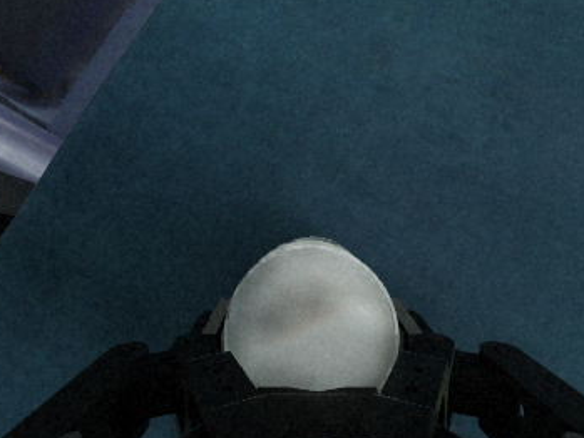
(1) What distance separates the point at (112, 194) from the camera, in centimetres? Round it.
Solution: 29 cm
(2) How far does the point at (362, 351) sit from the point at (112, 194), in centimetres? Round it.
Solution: 23 cm
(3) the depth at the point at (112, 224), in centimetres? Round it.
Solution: 29 cm
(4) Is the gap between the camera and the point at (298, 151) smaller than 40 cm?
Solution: yes
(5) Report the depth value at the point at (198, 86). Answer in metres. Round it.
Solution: 0.30 m
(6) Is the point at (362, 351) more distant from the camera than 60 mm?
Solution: yes
